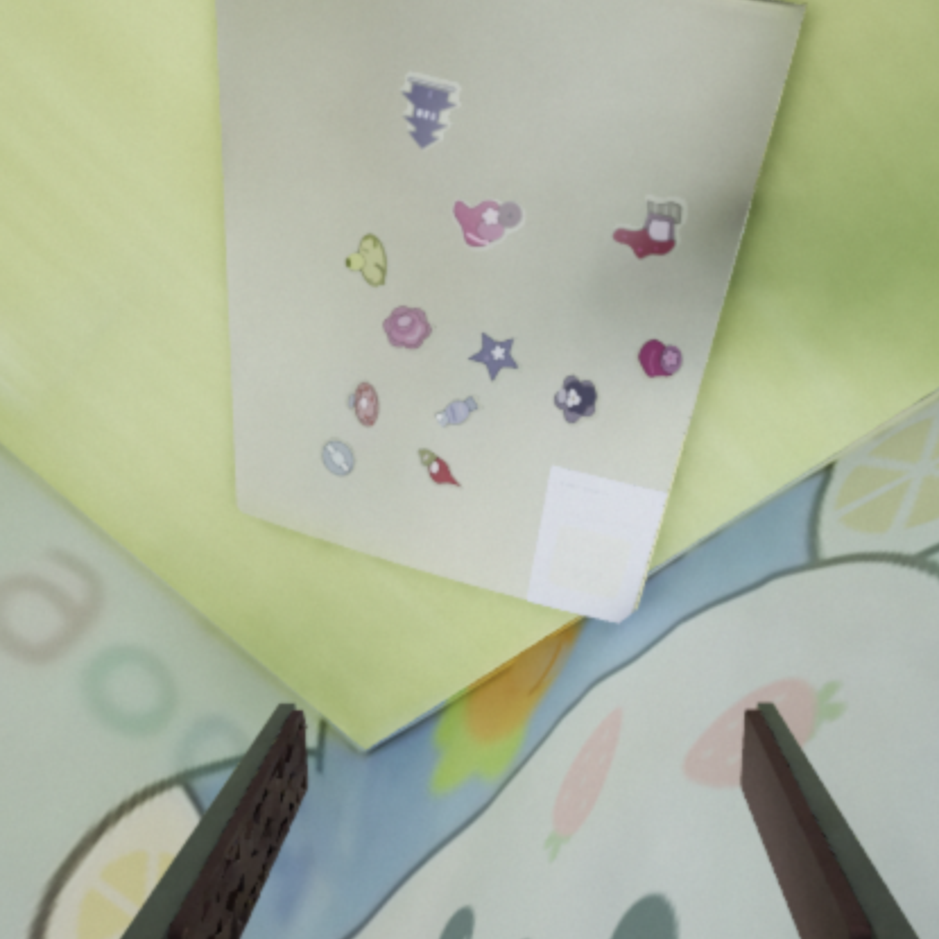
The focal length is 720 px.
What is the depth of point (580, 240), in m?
0.33
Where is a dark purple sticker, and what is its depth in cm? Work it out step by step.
Location: (426, 112)
Opposite edges: (418, 144), (436, 77)
Span in pixels = sqrt((436 - 418)**2 + (144 - 77)**2) = 69 px
Real span ~ 2.9 cm
Distance from the camera = focal length * real span / span in pixels = 720 * 2.9 / 69 = 30.3 cm
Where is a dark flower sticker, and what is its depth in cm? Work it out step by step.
Location: (582, 406)
Opposite edges: (554, 394), (599, 409)
Span in pixels = sqrt((599 - 554)**2 + (409 - 394)**2) = 47 px
Real span ~ 2.4 cm
Distance from the camera = focal length * real span / span in pixels = 720 * 2.4 / 47 = 36.8 cm
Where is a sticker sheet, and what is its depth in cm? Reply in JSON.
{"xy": [707, 84], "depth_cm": 29.6}
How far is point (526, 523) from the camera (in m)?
0.40
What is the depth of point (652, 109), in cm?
30.3
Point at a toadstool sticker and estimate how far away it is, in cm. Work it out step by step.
Location: (675, 216)
Opposite edges: (632, 248), (685, 199)
Span in pixels = sqrt((685 - 632)**2 + (248 - 199)**2) = 72 px
Real span ~ 3.1 cm
Distance from the camera = focal length * real span / span in pixels = 720 * 3.1 / 72 = 31.0 cm
